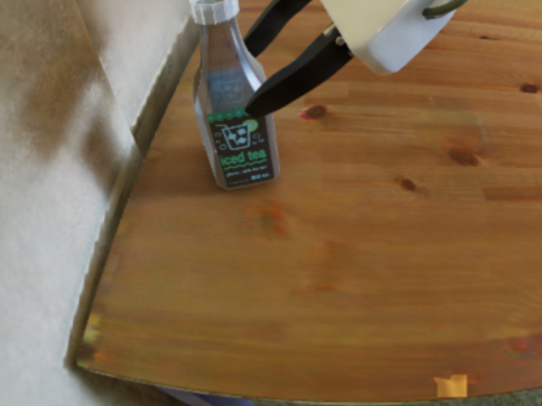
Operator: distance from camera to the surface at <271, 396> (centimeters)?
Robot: 27.9 cm
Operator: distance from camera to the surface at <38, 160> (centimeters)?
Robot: 29.8 cm
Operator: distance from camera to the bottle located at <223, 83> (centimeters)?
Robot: 30.7 cm
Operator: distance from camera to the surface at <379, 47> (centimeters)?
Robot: 21.4 cm
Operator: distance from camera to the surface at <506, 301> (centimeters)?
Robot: 29.4 cm
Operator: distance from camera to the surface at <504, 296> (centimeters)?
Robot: 29.7 cm
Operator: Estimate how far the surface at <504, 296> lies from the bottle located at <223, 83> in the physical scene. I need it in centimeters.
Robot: 29.4 cm
